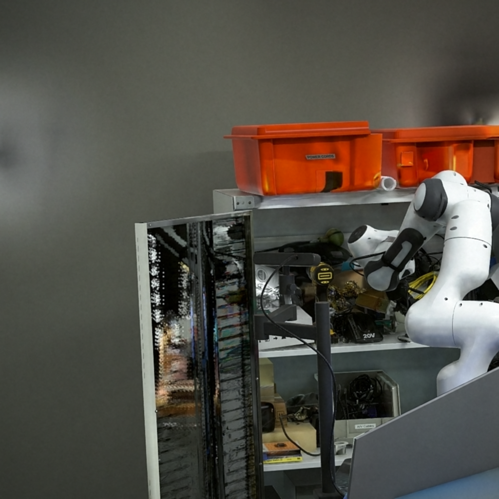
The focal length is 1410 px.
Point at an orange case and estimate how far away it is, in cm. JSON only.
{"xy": [267, 165], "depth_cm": 368.2}
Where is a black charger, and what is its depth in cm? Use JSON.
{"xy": [364, 322], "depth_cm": 398.6}
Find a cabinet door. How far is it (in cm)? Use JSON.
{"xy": [188, 402], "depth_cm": 362.8}
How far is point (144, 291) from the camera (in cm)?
347.4
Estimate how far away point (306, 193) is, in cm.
374.1
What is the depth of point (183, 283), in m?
3.60
